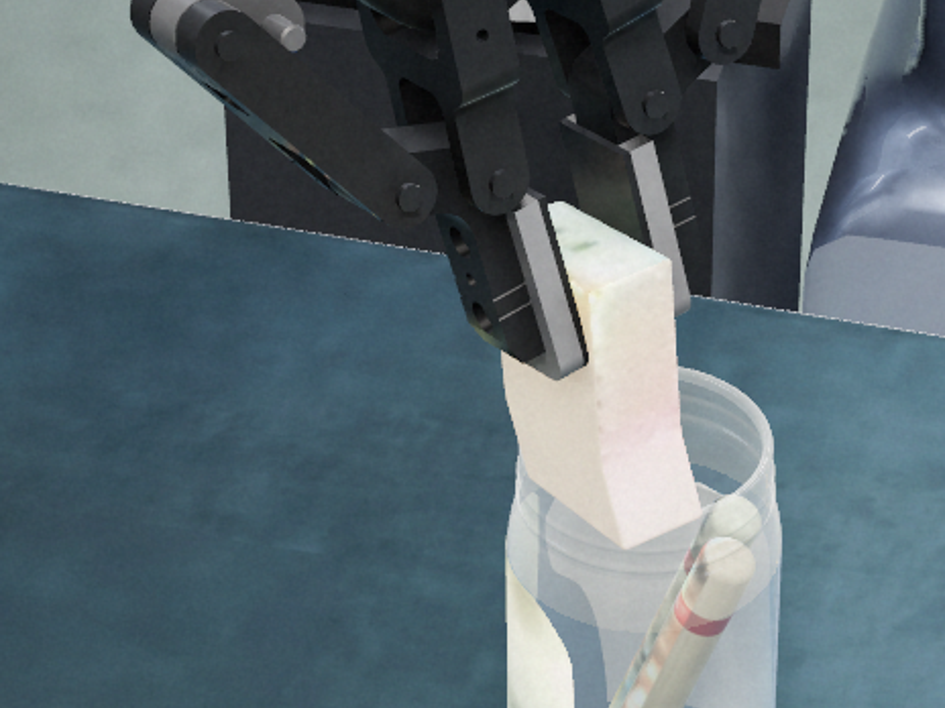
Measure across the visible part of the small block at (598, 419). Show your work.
True size ≈ 6.4 cm
Edge pixels: (573, 207), (614, 542)
Apparent size = √((614 − 573)² + (542 − 207)²) = 337 px
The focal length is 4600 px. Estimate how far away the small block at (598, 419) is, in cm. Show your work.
Distance from the camera = focal length × true size / apparent size = 4600 × 6.4 / 337 = 87.4 cm
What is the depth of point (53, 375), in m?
1.13
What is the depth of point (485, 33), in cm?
79.1
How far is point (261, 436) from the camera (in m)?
1.11
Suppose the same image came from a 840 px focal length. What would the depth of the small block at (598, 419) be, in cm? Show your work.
Distance from the camera = focal length × true size / apparent size = 840 × 6.4 / 337 = 16.0 cm
